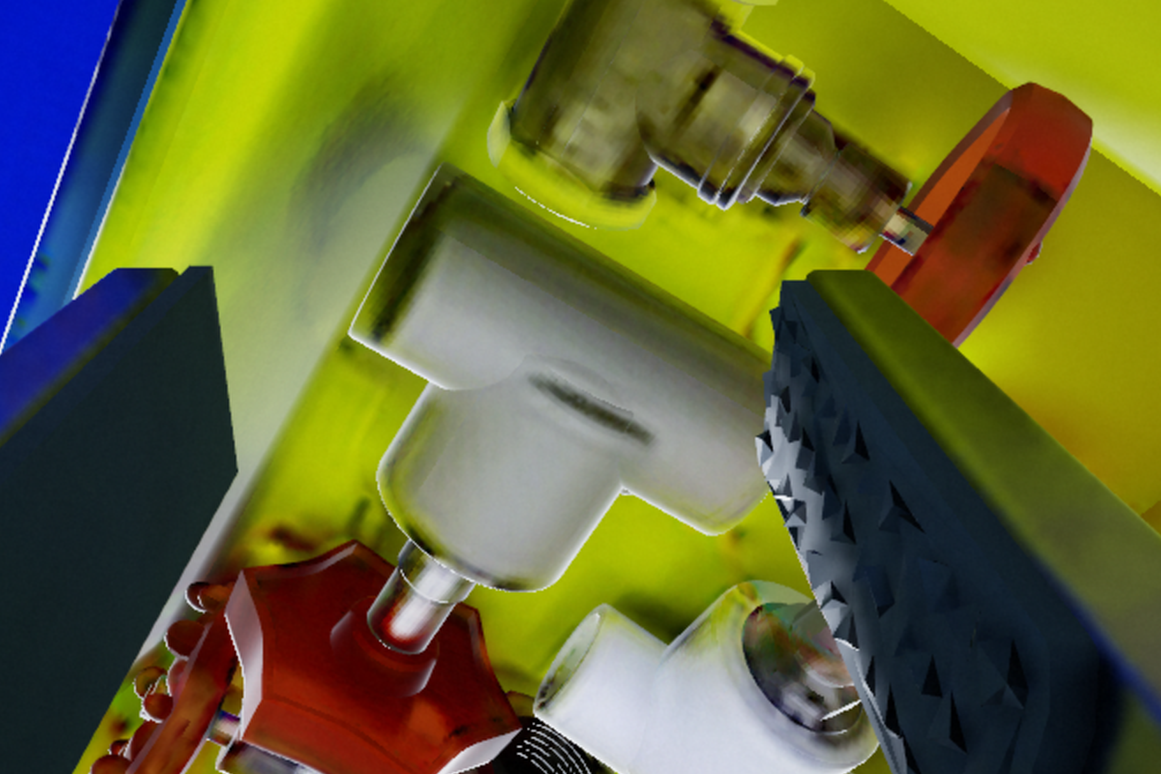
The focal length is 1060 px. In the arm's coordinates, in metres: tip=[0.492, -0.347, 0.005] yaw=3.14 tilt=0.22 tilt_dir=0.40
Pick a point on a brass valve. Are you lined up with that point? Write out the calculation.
Brass valve: at (667, 67)
Going straight down, the gripper lands at: (604, 162)
Error right in the image ≈ 0.008 m
Error up in the image ≈ 0.014 m
Image right, in the arm's axes = (cos(yaw), sin(yaw)) = (cos(3.14), sin(3.14)) = (-1.000, 0.002)
Image up, in the arm's axes = (-sin(yaw), cos(yaw)) = (-0.002, -1.000)
Move = error right × image right + error up × image up = 0.008 × (-1.000, 0.002) + 0.014 × (-0.002, -1.000) = (-0.008, -0.014) m
Target = tip + move = (0.492, -0.347) + (-0.008, -0.014) = (0.484, -0.361) m
Distance to move = √((-0.008)² + (-0.014)²) = 0.016 m
Lined up (within 0.02 m)? 0.016 < 0.02, so yes
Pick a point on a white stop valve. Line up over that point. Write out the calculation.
White stop valve: at (782, 759)
Going straight down, the gripper lands at: (604, 162)
Error right in the image ≈ 0.036 m
Error up in the image ≈ -0.098 m
Image right, in the arm's axes = (cos(yaw), sin(yaw)) = (cos(3.14), sin(3.14)) = (-1.000, 0.002)
Image up, in the arm's axes = (-sin(yaw), cos(yaw)) = (-0.002, -1.000)
Move = error right × image right + error up × image up = 0.036 × (-1.000, 0.002) + (-0.098) × (-0.002, -1.000) = (-0.036, 0.098) m
Target = tip + move = (0.492, -0.347) + (-0.036, 0.098) = (0.456, -0.249) m
Distance to move = √((-0.036)² + 0.098²) = 0.104 m
Lined up to begin with (within 0.02 m)? 0.104 ≥ 0.02, so no
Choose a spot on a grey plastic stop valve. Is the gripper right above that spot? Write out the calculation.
Grey plastic stop valve: at (512, 492)
Going straight down, the gripper lands at: (604, 162)
Error right in the image ≈ -0.011 m
Error up in the image ≈ -0.050 m
Image right, in the arm's axes = (cos(yaw), sin(yaw)) = (cos(3.14), sin(3.14)) = (-1.000, 0.002)
Image up, in the arm's axes = (-sin(yaw), cos(yaw)) = (-0.002, -1.000)
Move = error right × image right + error up × image up = -0.011 × (-1.000, 0.002) + (-0.050) × (-0.002, -1.000) = (0.011, 0.050) m
Target = tip + move = (0.492, -0.347) + (0.011, 0.050) = (0.503, -0.297) m
Distance to move = √(0.011² + 0.050²) = 0.051 m
Lined up (within 0.02 m)? 0.051 ≥ 0.02, so no
